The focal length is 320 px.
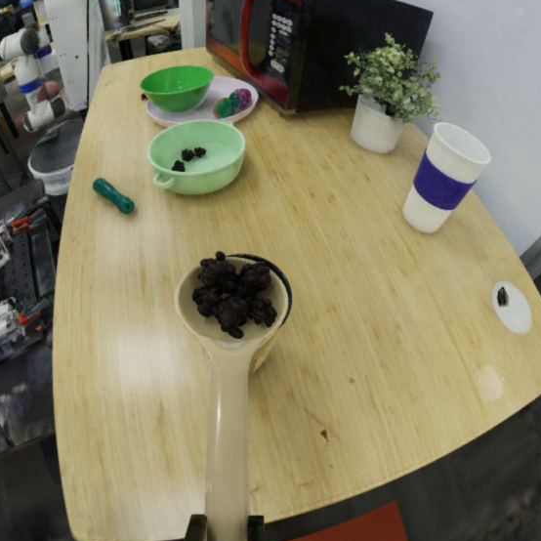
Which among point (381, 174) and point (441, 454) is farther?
point (381, 174)

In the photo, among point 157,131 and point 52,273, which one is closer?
point 52,273

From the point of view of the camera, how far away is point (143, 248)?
1.374 ft

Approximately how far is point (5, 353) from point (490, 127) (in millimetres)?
986

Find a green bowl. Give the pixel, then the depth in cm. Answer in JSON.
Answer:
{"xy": [188, 92], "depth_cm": 55.7}

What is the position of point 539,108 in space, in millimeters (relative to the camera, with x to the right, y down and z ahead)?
(496, -310, 399)

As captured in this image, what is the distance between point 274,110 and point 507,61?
50.9 centimetres

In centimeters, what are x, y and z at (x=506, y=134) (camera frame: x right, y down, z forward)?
(47.4, -28.4, 49.2)

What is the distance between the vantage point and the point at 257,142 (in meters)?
0.57

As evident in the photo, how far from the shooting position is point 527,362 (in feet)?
1.20

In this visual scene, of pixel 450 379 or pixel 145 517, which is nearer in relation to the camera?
pixel 145 517

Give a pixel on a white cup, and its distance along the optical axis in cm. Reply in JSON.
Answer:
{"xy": [442, 167], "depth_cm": 37.2}

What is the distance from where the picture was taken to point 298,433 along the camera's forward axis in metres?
0.30

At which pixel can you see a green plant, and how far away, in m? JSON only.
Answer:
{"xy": [385, 114], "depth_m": 0.529}

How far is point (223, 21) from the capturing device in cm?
65.1

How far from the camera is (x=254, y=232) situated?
1.461ft

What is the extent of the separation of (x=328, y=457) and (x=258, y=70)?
711 millimetres

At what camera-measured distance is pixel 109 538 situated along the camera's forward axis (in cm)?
21.8

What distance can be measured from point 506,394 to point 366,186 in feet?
1.28

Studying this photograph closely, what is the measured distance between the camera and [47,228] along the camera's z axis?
1.755 feet
